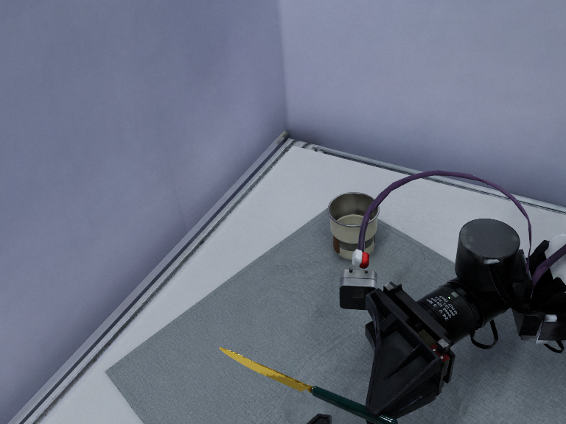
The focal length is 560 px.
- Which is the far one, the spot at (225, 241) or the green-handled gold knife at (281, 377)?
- The spot at (225, 241) is farther.
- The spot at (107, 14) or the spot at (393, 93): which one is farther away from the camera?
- The spot at (393, 93).
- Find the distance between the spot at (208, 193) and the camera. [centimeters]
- 101.8 cm from the camera.
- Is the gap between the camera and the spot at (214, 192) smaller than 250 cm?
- Yes.
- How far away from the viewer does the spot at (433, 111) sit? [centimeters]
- Roughly 99.4 cm.
